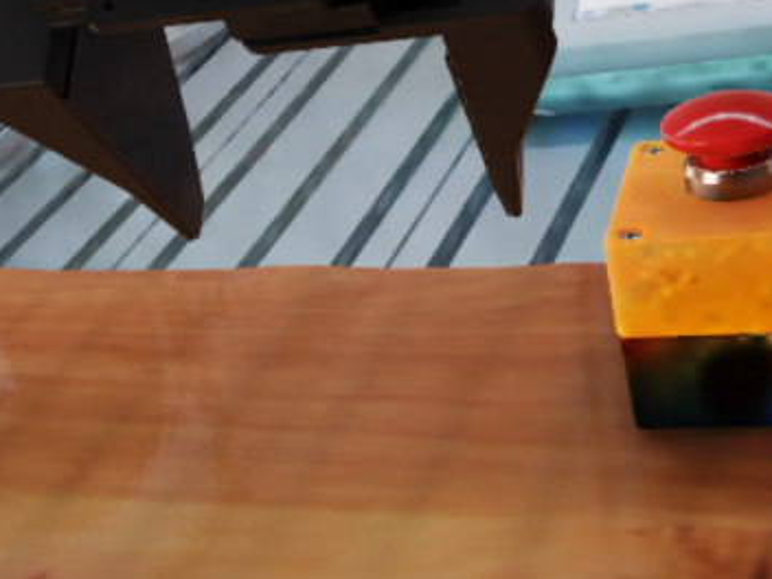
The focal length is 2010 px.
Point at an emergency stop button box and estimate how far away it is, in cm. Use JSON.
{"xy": [727, 319], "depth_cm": 59.0}
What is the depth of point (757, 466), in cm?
58.6
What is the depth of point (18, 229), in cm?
88.5
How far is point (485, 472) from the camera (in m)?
0.614
